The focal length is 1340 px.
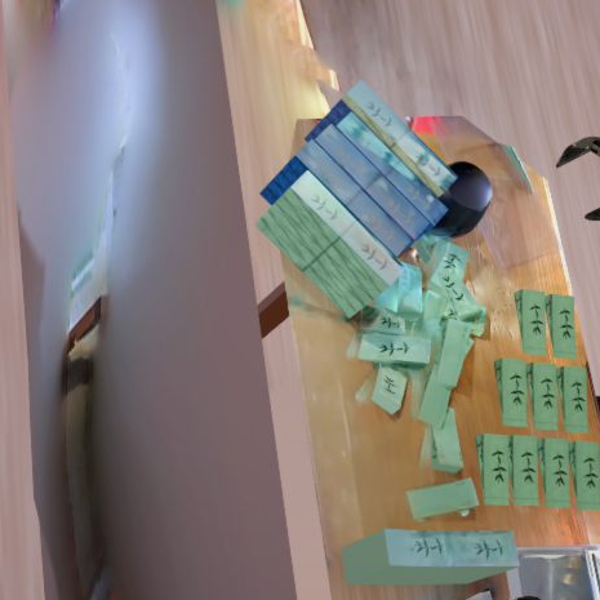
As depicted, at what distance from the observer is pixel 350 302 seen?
8.205ft

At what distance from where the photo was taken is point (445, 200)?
2631 mm

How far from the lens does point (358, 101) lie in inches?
98.79

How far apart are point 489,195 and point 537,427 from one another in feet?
1.553

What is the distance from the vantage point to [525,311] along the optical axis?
271.2 centimetres

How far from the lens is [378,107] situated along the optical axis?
252.6cm

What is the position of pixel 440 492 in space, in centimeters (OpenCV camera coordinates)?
(25.9, 35.4, 245.6)

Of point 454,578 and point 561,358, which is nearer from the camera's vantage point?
point 454,578

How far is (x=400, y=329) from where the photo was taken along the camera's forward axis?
2.550m

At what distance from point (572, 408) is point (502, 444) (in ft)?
0.701

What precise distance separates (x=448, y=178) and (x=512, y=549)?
70.4 centimetres

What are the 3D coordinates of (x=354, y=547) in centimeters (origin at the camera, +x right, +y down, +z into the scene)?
(9.3, 42.7, 230.1)

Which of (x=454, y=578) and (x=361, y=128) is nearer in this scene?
(x=454, y=578)

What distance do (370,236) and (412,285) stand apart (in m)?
0.213

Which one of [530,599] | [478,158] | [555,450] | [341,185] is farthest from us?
[478,158]

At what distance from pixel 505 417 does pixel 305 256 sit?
0.513m

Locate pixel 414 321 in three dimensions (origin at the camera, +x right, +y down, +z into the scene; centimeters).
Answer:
(22.1, 4.2, 257.1)

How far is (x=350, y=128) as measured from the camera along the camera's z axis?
98.61 inches

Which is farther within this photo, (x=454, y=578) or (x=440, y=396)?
(x=440, y=396)

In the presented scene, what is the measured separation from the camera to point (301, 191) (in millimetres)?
2398

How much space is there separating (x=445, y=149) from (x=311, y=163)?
0.477m

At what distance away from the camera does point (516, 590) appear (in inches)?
95.84

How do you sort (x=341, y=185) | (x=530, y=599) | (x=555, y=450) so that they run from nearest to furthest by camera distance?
(x=530, y=599), (x=341, y=185), (x=555, y=450)
